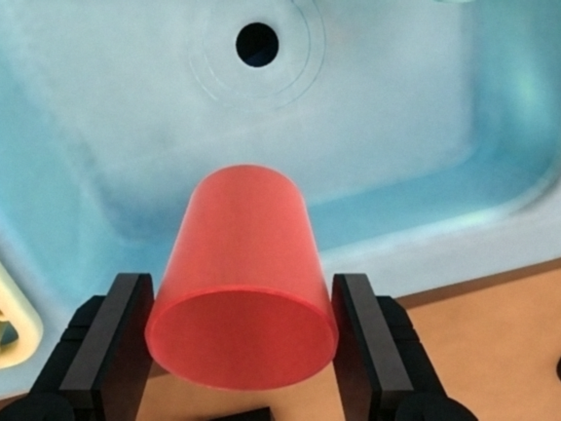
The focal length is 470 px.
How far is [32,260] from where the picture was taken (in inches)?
6.93

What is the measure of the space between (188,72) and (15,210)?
88 millimetres

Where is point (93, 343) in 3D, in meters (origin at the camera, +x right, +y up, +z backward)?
(-0.034, -0.024, -0.082)

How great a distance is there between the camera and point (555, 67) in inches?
6.59

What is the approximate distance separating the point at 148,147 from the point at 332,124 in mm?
85

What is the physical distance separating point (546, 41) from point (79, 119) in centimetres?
18.4

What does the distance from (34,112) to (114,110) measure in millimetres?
32

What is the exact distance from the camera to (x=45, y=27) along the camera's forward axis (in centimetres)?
18.0

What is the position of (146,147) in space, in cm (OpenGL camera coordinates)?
(-6.1, 2.9, -21.1)

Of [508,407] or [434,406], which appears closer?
[434,406]

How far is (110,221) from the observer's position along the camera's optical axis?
228mm

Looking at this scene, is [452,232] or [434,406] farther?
[452,232]

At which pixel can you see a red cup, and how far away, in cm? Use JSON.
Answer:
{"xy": [231, 250], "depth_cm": 9.8}

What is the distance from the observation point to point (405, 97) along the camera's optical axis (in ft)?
0.699

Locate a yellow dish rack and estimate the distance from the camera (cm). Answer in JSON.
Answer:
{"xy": [21, 314], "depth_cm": 17.7}

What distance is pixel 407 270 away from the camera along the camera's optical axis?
0.195 meters

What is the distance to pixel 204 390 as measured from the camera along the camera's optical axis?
39.7 centimetres

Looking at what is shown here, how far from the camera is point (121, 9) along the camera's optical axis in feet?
0.590

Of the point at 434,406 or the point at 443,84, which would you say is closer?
the point at 434,406
